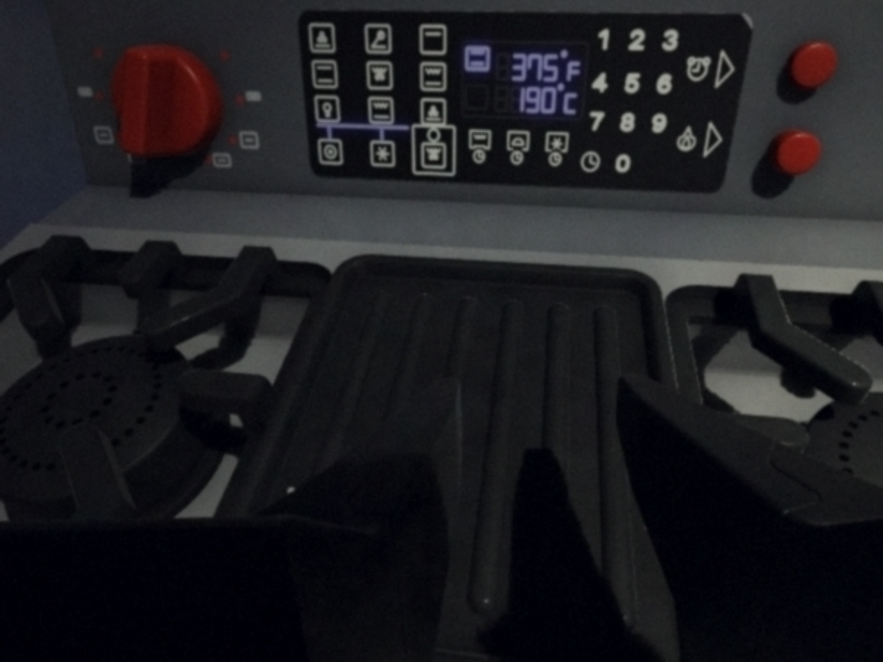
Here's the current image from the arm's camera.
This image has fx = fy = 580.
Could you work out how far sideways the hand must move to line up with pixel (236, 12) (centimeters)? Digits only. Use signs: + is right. -10.2
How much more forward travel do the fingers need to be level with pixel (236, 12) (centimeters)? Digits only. 13.9
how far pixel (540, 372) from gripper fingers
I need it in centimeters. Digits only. 5.1
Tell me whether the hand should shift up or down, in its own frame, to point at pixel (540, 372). down
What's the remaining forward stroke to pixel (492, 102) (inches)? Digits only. 5.1
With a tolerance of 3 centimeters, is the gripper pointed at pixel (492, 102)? no
